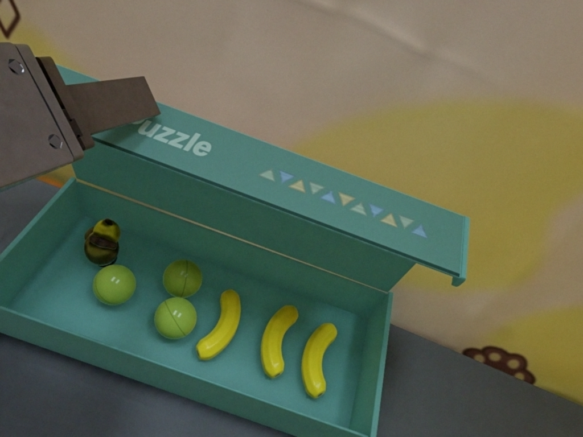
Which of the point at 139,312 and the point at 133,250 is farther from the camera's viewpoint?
the point at 133,250

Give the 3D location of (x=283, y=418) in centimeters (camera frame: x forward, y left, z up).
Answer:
(32.3, 0.6, -14.8)

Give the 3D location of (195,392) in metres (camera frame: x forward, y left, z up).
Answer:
(0.331, 0.073, -0.132)

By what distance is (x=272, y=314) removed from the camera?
1.337 ft

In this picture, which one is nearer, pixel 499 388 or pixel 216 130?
pixel 216 130

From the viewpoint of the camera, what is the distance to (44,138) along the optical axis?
0.492 feet

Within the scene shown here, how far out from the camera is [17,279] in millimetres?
360

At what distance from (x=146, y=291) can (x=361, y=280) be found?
0.635 ft

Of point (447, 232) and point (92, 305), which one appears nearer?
point (447, 232)

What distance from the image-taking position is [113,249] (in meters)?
0.385

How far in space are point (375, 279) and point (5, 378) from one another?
299 millimetres

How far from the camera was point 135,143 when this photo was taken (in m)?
0.252

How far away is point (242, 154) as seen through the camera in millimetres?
268

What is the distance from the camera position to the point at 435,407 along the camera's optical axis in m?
0.387

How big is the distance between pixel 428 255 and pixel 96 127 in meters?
0.188

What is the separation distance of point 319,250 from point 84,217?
238 mm

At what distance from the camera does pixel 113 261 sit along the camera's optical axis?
15.77 inches
